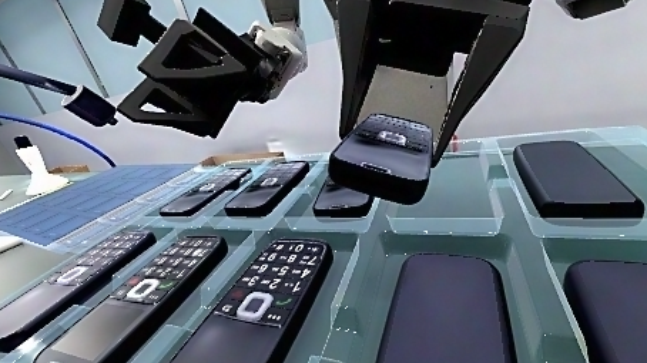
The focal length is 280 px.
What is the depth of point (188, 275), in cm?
19.8
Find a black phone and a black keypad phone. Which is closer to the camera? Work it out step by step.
Black phone: pixel (378, 150), depth ≈ 16.2 cm
Black keypad phone: pixel (183, 269), depth ≈ 20.5 cm
Comparison: 16.2 < 20.5
Closer to the camera: black phone
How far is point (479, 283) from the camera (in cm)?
13.9
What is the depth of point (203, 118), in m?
0.26
